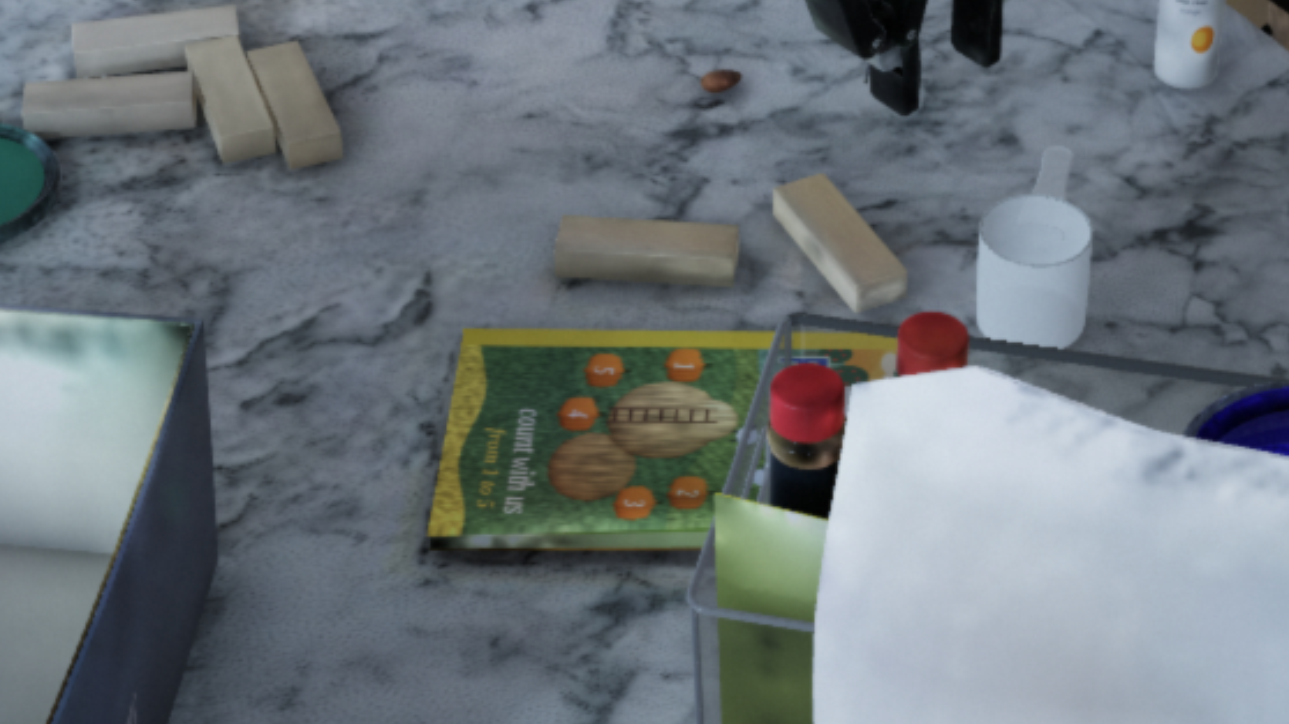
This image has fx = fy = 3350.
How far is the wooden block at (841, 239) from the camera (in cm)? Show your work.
Real size ≈ 2.8 cm
Opposite edges: (814, 263), (865, 220)
Size in the image = √((865 - 814)² + (263 - 220)²) = 67 px
Distance = focal length · real size / size in the image = 3350 · 2.8 / 67 = 140.0 cm
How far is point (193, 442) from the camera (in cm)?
119.8
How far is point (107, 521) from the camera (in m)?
1.26
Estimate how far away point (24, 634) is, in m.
1.24
